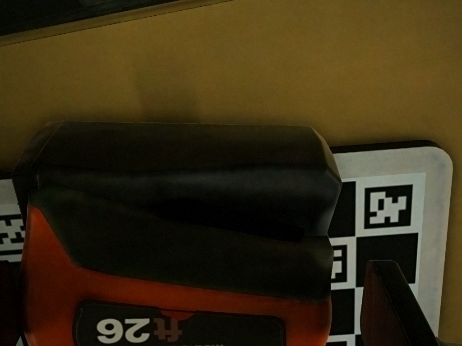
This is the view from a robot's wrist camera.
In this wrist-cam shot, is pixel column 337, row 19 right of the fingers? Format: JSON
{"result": true}
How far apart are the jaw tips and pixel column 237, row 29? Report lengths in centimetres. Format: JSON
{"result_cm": 6.5}
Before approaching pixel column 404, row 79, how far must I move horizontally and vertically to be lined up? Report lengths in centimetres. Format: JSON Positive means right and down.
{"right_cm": 6.1, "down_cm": -3.9}
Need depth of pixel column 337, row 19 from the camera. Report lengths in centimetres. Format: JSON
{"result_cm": 15.2}
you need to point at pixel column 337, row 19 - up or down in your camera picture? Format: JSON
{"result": "up"}
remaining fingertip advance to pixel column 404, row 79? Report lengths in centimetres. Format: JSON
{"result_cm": 3.4}
